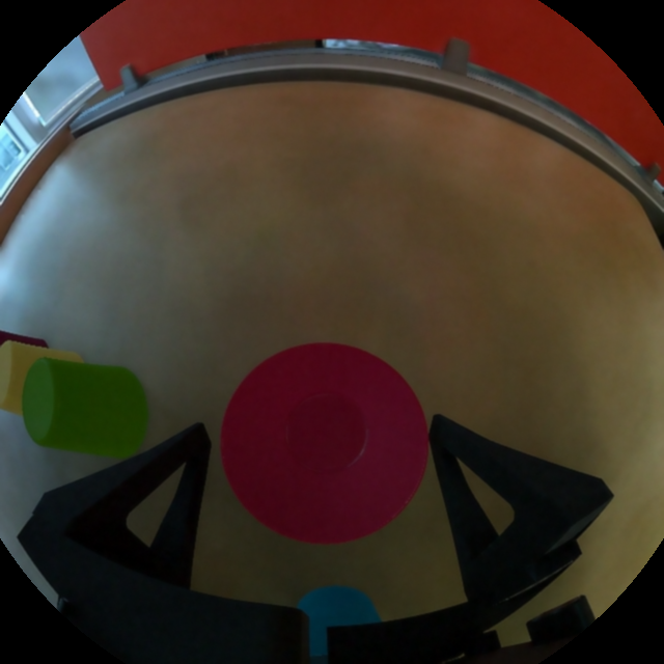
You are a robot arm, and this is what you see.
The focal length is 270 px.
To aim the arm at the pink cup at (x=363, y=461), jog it 1.1 inches right and 2.1 inches down.
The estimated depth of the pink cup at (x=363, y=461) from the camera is 6.1 inches.
